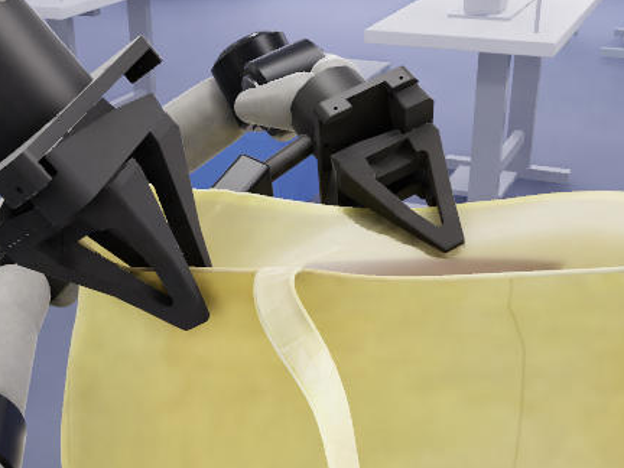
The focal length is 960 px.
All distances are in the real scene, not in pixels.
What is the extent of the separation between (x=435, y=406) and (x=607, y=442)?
8.5 cm

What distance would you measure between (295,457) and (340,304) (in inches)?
3.21

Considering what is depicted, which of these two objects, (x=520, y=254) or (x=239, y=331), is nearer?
(x=239, y=331)

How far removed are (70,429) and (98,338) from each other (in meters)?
0.06

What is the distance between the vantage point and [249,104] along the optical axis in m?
0.66

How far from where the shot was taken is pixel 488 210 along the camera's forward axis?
0.57m

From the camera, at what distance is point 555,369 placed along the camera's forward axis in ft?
1.40

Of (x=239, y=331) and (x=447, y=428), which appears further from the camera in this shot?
(x=447, y=428)

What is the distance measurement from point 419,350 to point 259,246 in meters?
0.16

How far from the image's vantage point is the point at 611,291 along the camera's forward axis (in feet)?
1.25

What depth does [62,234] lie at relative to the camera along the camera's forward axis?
0.37 m

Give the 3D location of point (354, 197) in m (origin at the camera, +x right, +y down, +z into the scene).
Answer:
(0.025, -0.022, 0.576)

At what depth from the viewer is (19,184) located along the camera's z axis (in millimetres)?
313

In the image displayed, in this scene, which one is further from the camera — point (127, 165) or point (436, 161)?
point (436, 161)

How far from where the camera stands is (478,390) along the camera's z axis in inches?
16.84

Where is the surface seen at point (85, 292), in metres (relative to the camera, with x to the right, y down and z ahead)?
(-0.101, 0.026, 0.423)

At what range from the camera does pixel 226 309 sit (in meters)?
0.40
